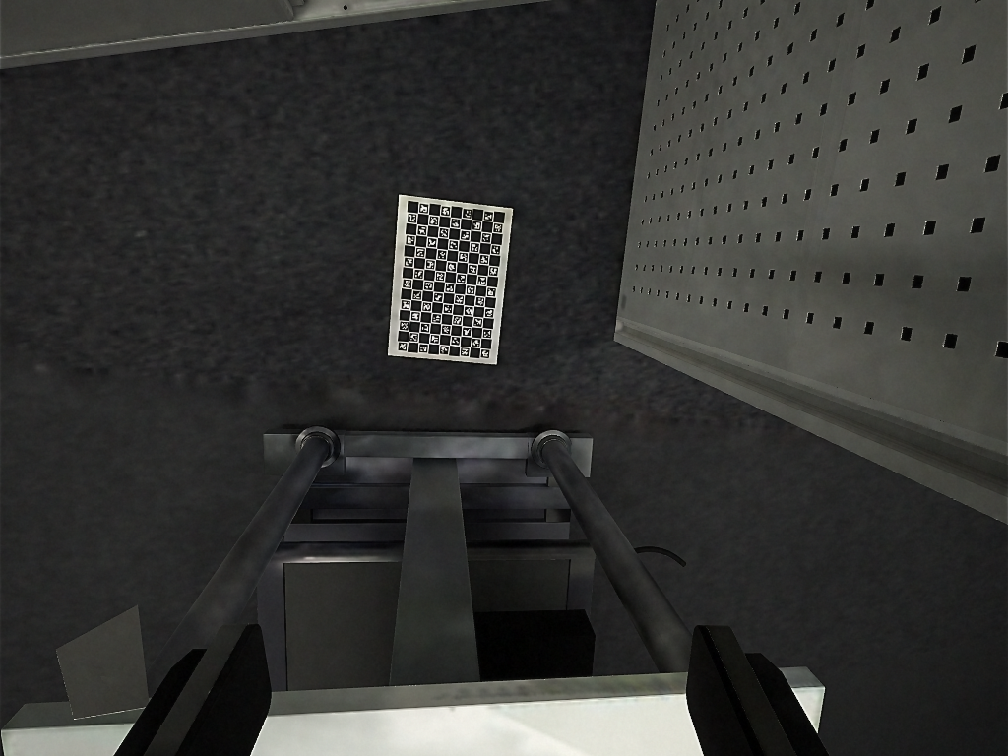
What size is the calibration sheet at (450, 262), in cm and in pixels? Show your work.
Actual span ≈ 29.6 cm
Opposite edges: (442, 360), (456, 201)
Span in pixels = √((456 - 442)² + (360 - 201)²) = 160 px
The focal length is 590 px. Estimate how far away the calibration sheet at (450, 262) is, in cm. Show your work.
Distance = focal length · actual span / span in pixels = 590 · 29.6 / 160 = 109.2 cm
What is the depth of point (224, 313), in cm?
107.1
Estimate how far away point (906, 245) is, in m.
0.437
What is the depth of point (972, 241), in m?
0.384
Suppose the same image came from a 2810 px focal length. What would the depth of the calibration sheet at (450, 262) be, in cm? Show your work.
Distance = focal length · actual span / span in pixels = 2810 · 29.6 / 160 = 519.9 cm
